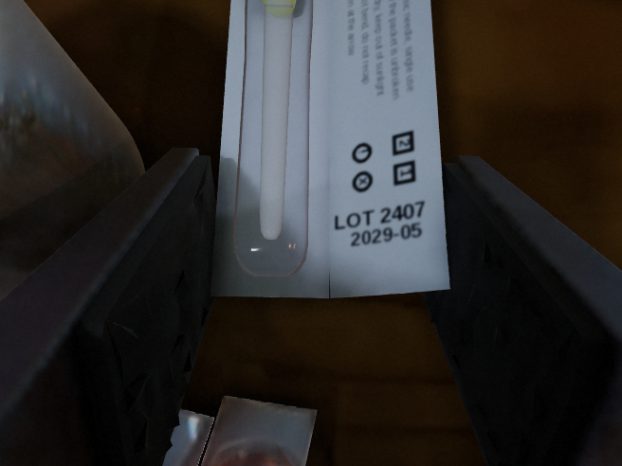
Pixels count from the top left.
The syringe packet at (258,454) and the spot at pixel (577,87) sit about 10.6 cm from each other.
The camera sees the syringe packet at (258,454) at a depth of 8.4 cm.
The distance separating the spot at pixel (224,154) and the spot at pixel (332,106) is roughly 2.0 cm.
